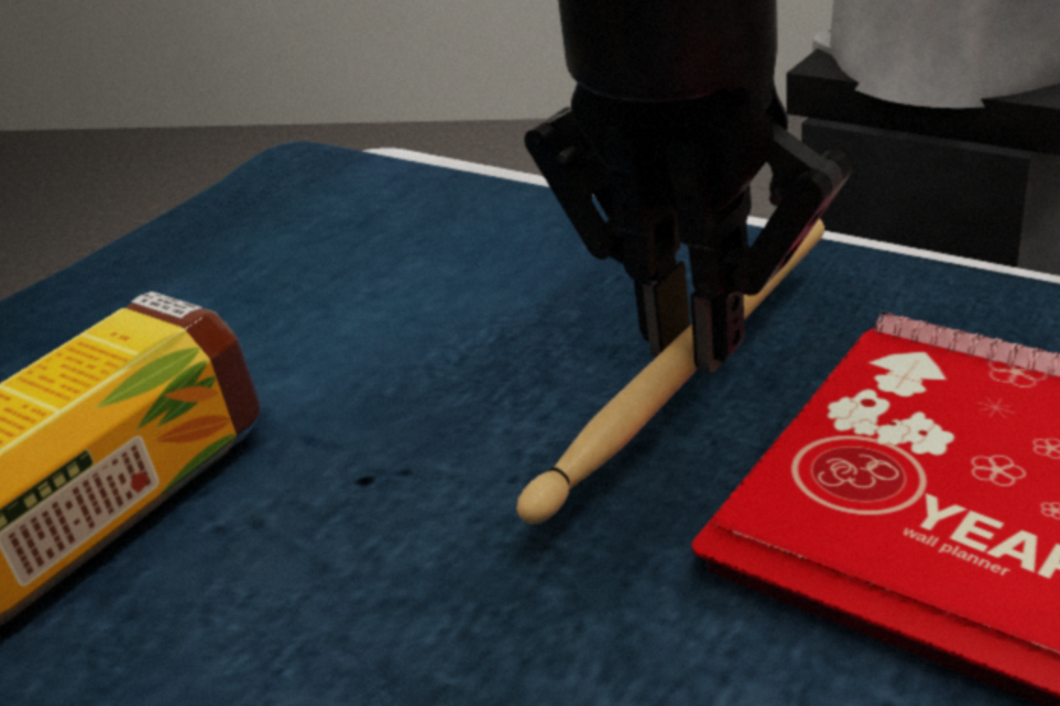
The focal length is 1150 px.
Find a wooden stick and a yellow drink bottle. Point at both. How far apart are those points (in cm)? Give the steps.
Wooden stick: pixel (655, 378), depth ≈ 45.3 cm
Yellow drink bottle: pixel (50, 444), depth ≈ 41.5 cm
Offset across the image ≈ 22.2 cm
Depth offset = 45.3 − 41.5 = 3.8 cm
Total distance = √(offset across the image² + depth offset²) = √(22.2² + 3.8²) = 22.5 cm
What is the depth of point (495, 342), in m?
0.548
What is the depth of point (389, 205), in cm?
68.5
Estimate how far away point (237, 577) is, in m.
0.433
